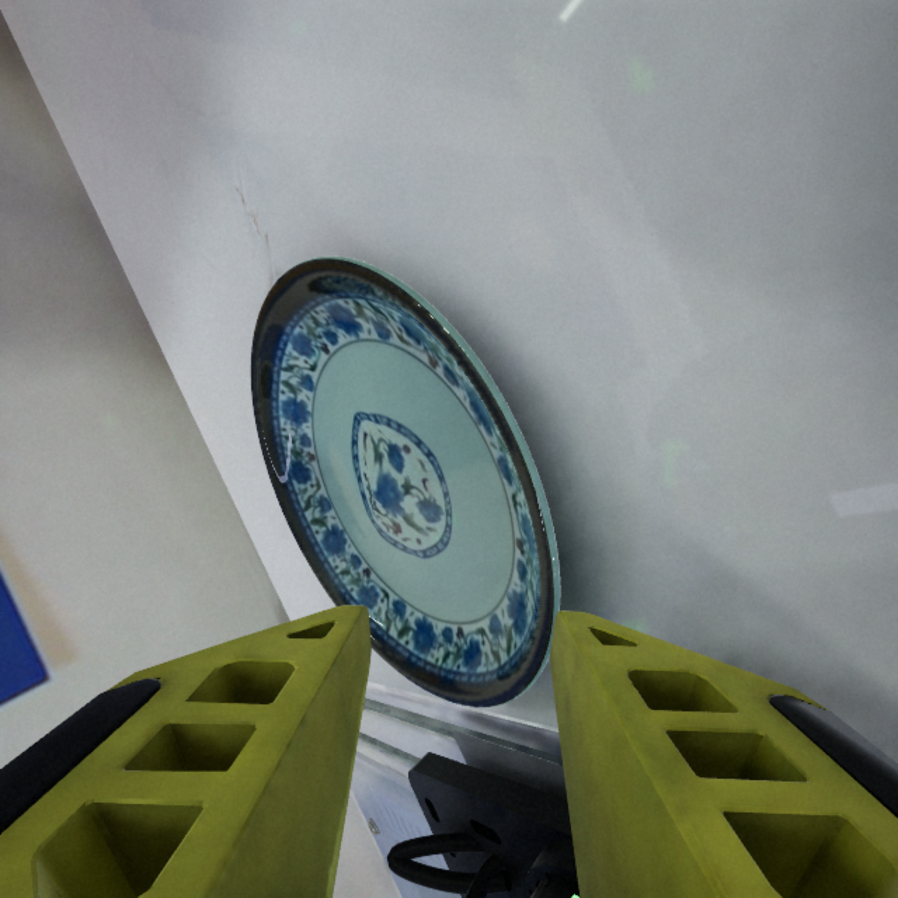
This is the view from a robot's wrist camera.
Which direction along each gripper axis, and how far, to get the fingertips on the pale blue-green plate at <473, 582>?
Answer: right 4 mm / down 37 mm / forward 54 mm
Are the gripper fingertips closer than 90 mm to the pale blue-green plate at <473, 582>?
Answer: yes
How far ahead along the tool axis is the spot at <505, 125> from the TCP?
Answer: roughly 54 mm
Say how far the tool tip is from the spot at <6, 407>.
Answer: roughly 392 mm
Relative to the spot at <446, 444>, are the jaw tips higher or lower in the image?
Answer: lower
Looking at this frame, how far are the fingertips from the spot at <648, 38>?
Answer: roughly 107 mm
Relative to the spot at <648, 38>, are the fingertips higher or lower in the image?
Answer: lower
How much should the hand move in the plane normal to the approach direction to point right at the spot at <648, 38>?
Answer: right 30 mm / up 97 mm
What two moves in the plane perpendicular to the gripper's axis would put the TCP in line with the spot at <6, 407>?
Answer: left 313 mm / down 46 mm
